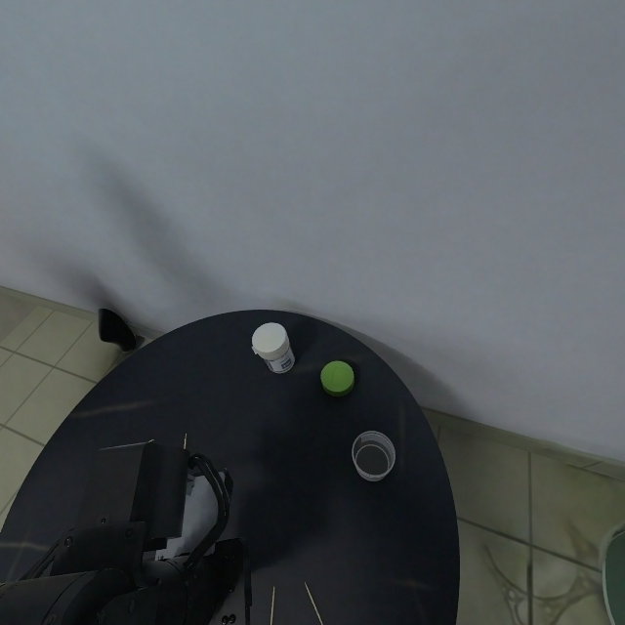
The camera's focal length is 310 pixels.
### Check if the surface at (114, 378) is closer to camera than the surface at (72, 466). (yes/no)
no

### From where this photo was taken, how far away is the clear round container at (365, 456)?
0.419 m

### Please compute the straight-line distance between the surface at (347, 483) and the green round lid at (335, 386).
0.126 m

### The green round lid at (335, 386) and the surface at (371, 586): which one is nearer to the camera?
the surface at (371, 586)

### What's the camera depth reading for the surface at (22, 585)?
0.145 m

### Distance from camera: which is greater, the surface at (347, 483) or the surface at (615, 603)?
the surface at (615, 603)

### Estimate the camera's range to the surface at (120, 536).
0.187 m

